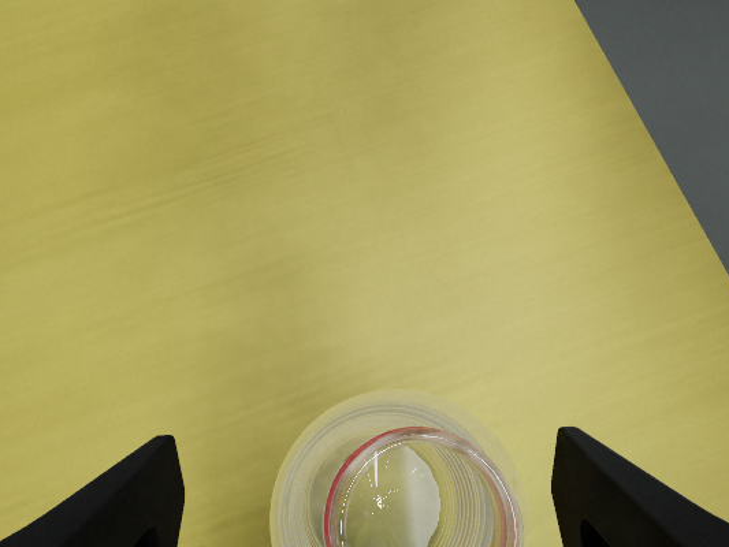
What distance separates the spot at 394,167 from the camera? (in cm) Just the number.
36
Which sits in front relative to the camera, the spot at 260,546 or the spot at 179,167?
spot at 260,546
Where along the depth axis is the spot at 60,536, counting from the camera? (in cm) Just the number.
7
